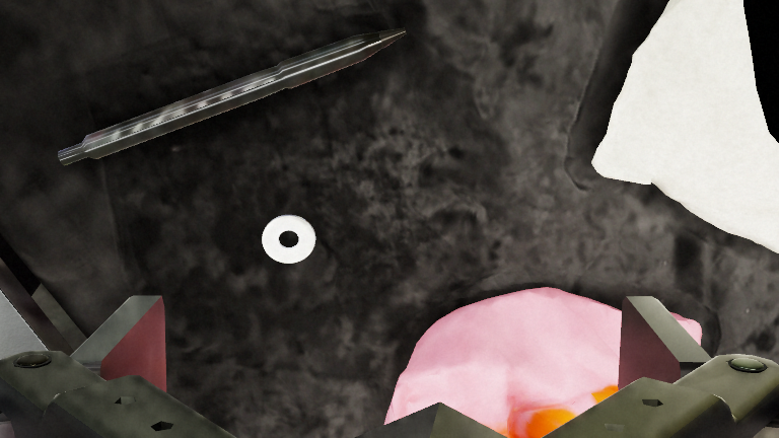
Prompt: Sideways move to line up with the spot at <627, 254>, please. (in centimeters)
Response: 10.2 cm to the right

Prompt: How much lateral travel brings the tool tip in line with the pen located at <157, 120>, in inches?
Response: 3.5 in to the left

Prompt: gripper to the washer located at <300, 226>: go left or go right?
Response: left

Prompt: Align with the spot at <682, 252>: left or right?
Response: right

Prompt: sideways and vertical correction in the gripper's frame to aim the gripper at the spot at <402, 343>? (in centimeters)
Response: 0.5 cm to the right, then 7.7 cm down

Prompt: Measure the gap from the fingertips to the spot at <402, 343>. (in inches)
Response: roughly 8.7 in

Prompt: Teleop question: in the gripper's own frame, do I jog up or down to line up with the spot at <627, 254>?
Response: down

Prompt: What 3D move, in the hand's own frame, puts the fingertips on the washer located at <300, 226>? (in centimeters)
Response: 3.7 cm to the left, then 2.2 cm down, then 19.4 cm forward

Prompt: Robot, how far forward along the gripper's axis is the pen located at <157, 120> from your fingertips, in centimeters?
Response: roughly 17.6 cm

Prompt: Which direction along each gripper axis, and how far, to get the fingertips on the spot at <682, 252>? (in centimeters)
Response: 12.5 cm to the right, then 3.5 cm down, then 20.5 cm forward

